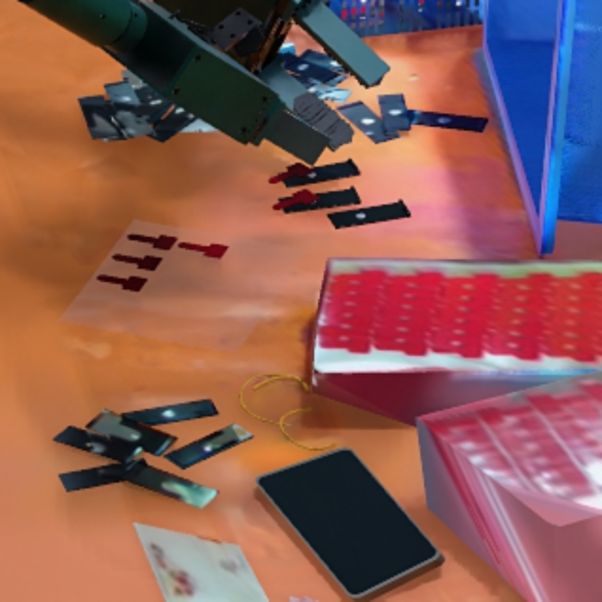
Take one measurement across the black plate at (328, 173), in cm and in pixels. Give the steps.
True size: about 5.7 cm
Edge pixels: (284, 181), (357, 167)
Size in the image = sqrt((357 - 284)^2 + (181 - 167)^2) = 74 px
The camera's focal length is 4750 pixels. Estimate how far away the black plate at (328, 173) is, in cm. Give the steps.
Depth = focal length * true size / size in the image = 4750 * 5.7 / 74 = 365.9 cm
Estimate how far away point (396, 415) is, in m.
3.231
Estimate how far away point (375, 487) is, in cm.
315.7
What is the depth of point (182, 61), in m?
3.294
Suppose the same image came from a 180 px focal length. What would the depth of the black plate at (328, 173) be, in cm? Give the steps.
Depth = focal length * true size / size in the image = 180 * 5.7 / 74 = 13.9 cm
